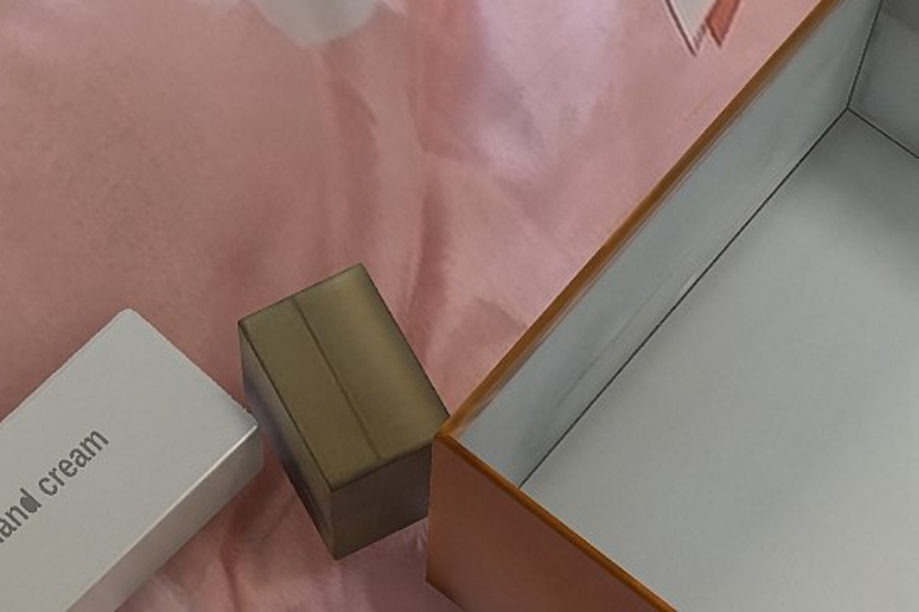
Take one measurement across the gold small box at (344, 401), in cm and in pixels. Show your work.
Physical span ≈ 7.7 cm
Edges: (286, 296), (412, 524)
Span in pixels = √((412 - 286)² + (524 - 296)²) = 260 px
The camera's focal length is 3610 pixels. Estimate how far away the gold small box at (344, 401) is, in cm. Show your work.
Distance = focal length × physical span / span in pixels = 3610 × 7.7 / 260 = 106.9 cm
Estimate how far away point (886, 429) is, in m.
1.044
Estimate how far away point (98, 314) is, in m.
1.060
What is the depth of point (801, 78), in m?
1.009
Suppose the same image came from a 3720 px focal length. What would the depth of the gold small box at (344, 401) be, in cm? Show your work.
Distance = focal length × physical span / span in pixels = 3720 × 7.7 / 260 = 110.2 cm
